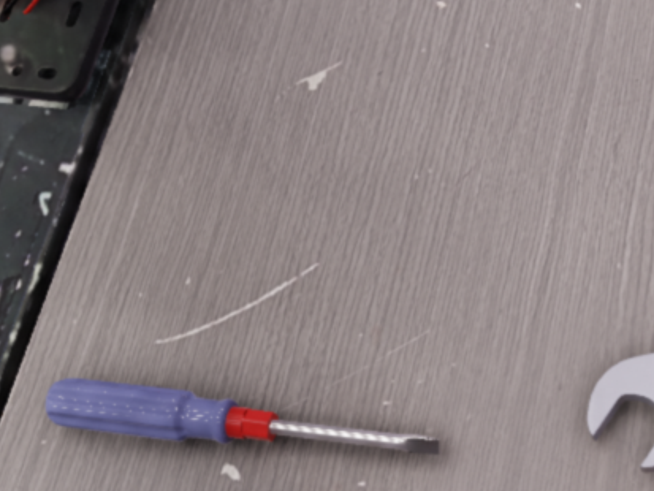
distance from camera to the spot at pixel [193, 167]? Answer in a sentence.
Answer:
The z-distance from the camera to the spot at pixel [193, 167] is 0.581 m.
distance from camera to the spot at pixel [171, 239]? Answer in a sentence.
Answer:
The spot at pixel [171, 239] lies at roughly 0.567 m from the camera.
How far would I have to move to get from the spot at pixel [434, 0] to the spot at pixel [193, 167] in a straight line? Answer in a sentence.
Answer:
The 3D distance between the spot at pixel [434, 0] and the spot at pixel [193, 167] comes to 0.140 m.
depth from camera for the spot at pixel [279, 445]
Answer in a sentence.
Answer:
Along the camera's viewing axis, the spot at pixel [279, 445] is 0.508 m out.
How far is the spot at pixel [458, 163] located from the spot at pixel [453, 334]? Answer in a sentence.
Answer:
The 3D distance between the spot at pixel [458, 163] and the spot at pixel [453, 334] comes to 0.082 m.
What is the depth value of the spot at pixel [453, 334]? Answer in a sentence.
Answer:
The distance from the camera to the spot at pixel [453, 334] is 0.504 m.
